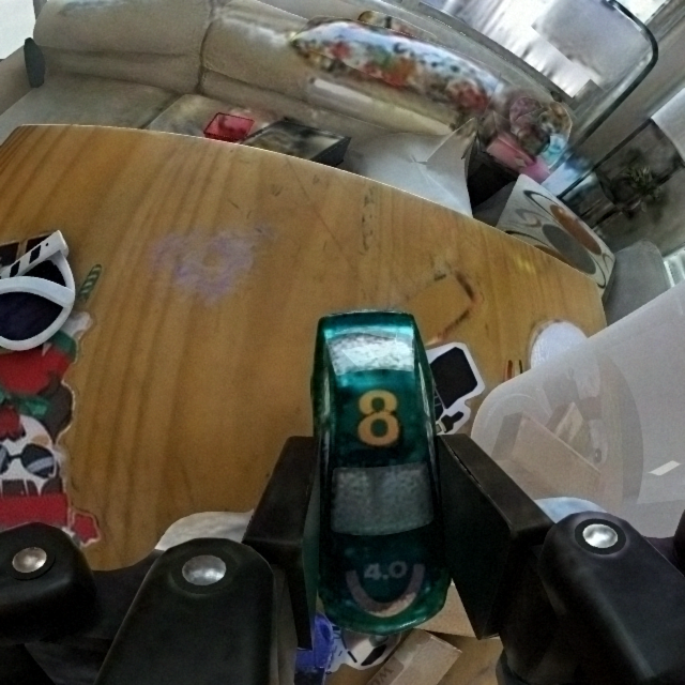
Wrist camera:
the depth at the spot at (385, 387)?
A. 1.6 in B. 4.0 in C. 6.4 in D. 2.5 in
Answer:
D. 2.5 in
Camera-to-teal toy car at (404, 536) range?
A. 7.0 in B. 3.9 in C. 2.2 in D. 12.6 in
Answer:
C. 2.2 in
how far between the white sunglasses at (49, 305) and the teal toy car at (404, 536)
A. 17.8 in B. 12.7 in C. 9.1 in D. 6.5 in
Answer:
D. 6.5 in
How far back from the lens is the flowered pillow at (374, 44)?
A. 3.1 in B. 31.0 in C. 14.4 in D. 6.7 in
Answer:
B. 31.0 in
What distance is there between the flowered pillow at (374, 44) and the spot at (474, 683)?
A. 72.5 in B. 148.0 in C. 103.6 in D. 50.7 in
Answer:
D. 50.7 in
